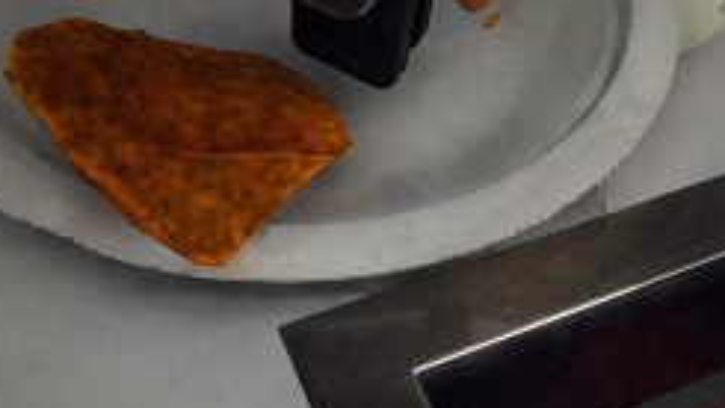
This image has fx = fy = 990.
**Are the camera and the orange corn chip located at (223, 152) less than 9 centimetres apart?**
No.

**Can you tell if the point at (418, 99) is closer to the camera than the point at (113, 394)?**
No.

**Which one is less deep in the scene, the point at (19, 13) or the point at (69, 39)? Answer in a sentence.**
The point at (69, 39) is the nearer one.

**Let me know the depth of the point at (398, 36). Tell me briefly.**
Around 17.6 centimetres.

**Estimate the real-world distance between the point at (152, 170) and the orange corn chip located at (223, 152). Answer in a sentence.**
It's about 1.2 centimetres.

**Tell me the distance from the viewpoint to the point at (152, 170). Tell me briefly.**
Somewhere near 16.0 centimetres.

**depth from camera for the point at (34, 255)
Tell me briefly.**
About 17.4 centimetres from the camera.

